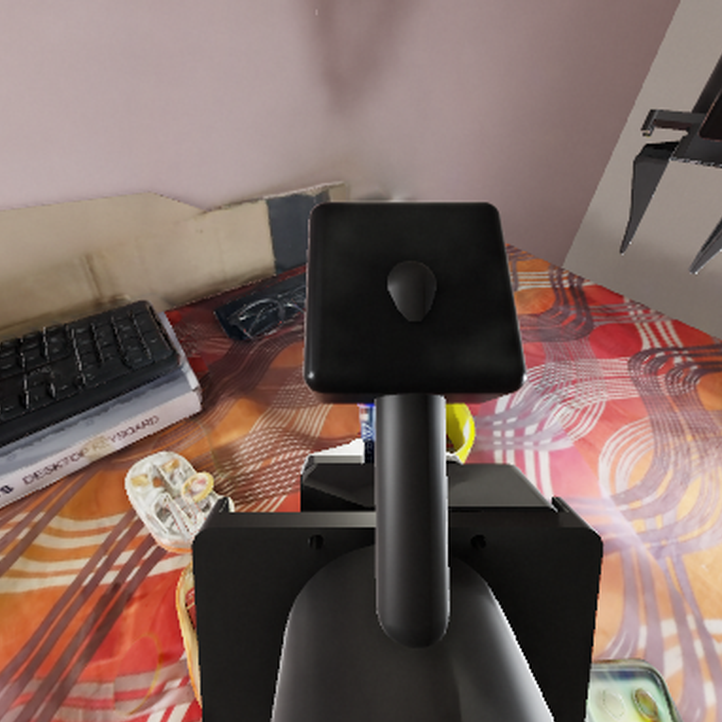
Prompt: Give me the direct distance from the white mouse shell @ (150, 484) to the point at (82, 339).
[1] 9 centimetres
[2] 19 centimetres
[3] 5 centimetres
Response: 2

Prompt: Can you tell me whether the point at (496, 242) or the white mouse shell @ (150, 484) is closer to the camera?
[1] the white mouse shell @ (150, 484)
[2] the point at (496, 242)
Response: 2

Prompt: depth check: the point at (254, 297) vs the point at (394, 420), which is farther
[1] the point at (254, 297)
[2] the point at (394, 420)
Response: 1

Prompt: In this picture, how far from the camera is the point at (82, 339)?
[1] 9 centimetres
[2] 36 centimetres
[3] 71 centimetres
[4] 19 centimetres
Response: 2

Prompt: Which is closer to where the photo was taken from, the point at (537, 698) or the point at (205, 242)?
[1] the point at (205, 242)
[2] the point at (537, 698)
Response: 2

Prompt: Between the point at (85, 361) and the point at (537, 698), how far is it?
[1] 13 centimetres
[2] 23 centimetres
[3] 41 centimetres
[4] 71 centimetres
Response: 3

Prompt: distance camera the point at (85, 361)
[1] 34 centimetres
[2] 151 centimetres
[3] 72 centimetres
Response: 1

